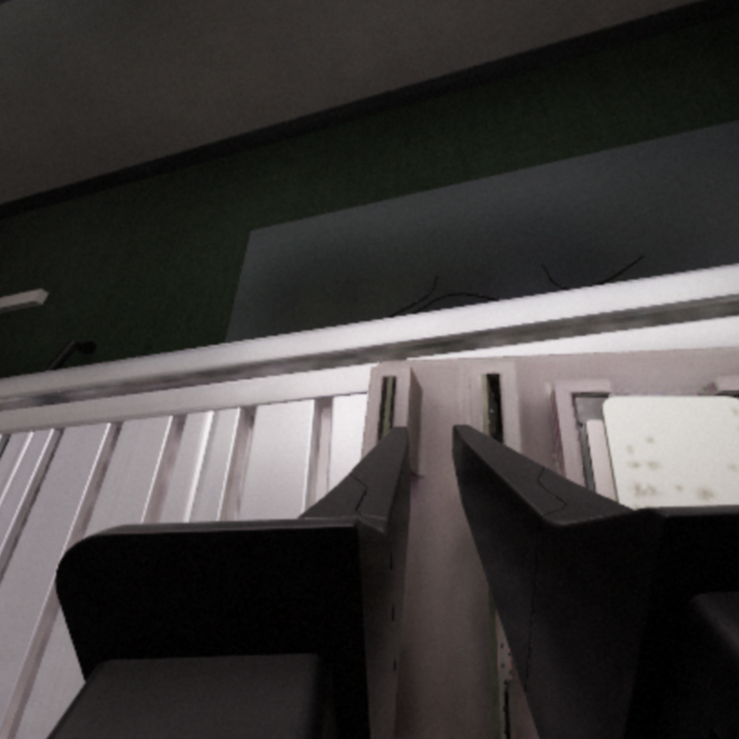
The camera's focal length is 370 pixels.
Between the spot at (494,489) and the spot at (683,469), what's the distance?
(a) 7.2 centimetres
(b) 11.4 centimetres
a

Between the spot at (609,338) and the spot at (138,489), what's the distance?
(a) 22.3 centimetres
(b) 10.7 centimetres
a

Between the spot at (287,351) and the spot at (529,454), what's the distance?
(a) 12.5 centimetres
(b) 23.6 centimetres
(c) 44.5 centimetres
a

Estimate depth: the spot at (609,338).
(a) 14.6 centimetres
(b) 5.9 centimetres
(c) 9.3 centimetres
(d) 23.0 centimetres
a

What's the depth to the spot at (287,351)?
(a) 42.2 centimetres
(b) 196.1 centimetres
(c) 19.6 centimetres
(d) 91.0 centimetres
c

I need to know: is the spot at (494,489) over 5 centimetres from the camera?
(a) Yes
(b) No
a

